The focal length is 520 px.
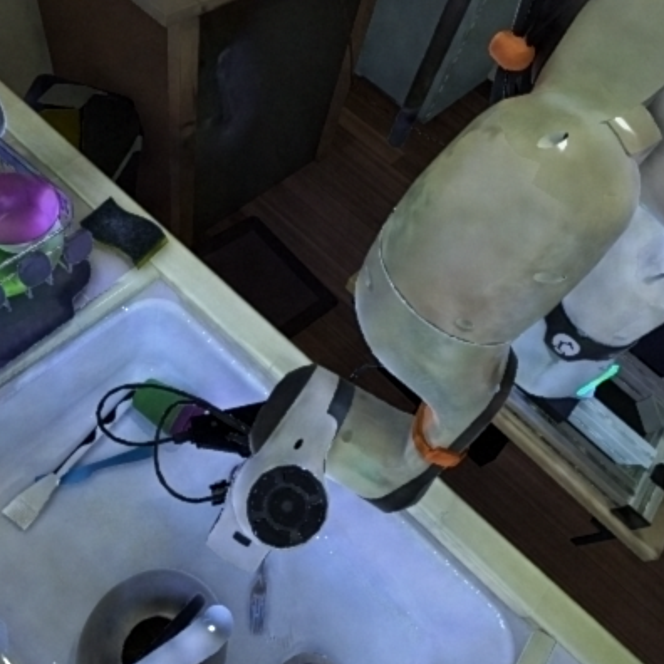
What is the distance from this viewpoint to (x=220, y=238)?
1969 mm

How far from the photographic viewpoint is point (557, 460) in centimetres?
80.2

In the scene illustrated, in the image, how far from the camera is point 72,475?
77.9cm

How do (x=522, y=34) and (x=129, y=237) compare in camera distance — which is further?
(x=129, y=237)

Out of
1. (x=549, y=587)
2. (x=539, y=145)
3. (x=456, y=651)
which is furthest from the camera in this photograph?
(x=456, y=651)

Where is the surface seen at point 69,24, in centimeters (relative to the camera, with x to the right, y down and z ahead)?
(-75.4, -87.8, 144.5)

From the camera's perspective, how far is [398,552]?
774mm

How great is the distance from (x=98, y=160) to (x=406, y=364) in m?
1.267

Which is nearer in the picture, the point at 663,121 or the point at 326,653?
the point at 663,121

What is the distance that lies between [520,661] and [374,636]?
214 millimetres

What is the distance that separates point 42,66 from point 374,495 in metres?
1.812

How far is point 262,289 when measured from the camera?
191.0 centimetres

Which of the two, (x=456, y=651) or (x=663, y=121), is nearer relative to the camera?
(x=663, y=121)

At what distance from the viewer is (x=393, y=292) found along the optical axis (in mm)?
309

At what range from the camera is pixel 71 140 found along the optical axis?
4.399 feet

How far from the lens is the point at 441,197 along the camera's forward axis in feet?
0.880

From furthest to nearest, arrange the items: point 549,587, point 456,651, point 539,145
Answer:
point 456,651 > point 549,587 > point 539,145

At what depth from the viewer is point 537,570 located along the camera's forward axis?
715 millimetres

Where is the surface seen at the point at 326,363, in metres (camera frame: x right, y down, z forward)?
(-0.029, 0.108, 1.842)

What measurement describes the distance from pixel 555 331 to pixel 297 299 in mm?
1306

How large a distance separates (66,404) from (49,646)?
326 mm

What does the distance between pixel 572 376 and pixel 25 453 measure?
0.805 metres

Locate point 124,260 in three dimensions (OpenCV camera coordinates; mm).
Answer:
(-320, -109, 785)
